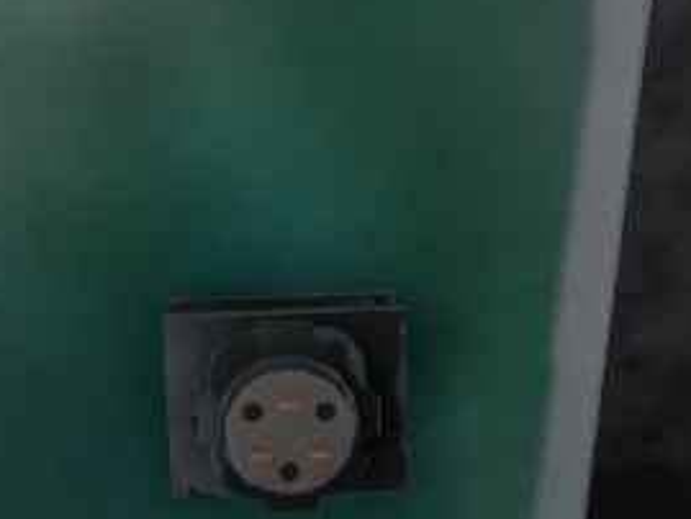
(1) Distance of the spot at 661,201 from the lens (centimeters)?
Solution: Roughly 102.6 centimeters
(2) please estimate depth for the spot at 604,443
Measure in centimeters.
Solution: Roughly 106.9 centimeters
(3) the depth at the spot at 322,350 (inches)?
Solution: Roughly 8.1 inches
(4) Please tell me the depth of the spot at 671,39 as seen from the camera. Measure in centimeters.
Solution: Roughly 99.6 centimeters
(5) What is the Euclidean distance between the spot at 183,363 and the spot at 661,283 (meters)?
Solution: Roughly 0.903 meters
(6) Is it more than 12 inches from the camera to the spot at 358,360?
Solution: No
